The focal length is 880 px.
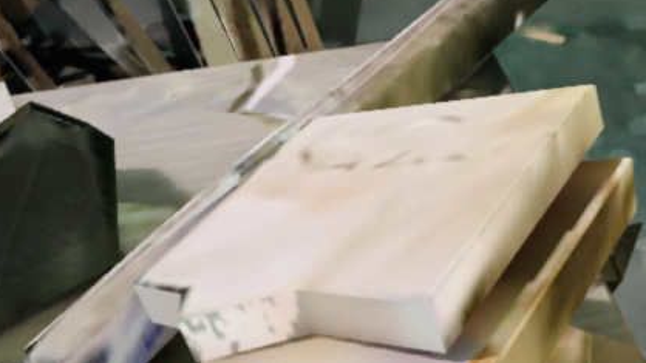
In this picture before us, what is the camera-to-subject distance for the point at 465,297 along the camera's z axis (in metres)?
0.151

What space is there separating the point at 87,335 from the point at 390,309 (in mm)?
111

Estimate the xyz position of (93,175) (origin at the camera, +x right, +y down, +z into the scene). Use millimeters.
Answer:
(-70, -2, 277)

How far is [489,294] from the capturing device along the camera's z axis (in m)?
0.160

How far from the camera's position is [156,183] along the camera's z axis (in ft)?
1.106

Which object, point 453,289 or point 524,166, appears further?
point 524,166

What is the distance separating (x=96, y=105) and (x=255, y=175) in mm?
204

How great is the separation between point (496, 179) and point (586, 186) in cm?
2.3

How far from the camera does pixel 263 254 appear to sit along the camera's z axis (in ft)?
0.590

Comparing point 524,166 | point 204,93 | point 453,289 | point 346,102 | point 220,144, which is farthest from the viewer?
point 204,93

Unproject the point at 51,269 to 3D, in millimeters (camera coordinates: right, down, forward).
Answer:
(-85, 28, 283)

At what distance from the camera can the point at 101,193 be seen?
0.925ft

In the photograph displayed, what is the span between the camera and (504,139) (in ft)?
0.596

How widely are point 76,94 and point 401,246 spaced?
288 mm

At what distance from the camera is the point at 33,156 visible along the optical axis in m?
0.267

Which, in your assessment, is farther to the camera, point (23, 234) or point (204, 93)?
point (204, 93)

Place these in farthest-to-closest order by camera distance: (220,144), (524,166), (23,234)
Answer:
(220,144)
(23,234)
(524,166)

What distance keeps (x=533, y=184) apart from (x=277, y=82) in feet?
0.776

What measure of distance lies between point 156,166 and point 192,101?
0.052m

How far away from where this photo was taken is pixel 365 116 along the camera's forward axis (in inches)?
8.78

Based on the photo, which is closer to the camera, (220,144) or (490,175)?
(490,175)

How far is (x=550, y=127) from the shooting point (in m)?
0.178

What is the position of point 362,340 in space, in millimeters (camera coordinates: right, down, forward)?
(7, 29, 159)
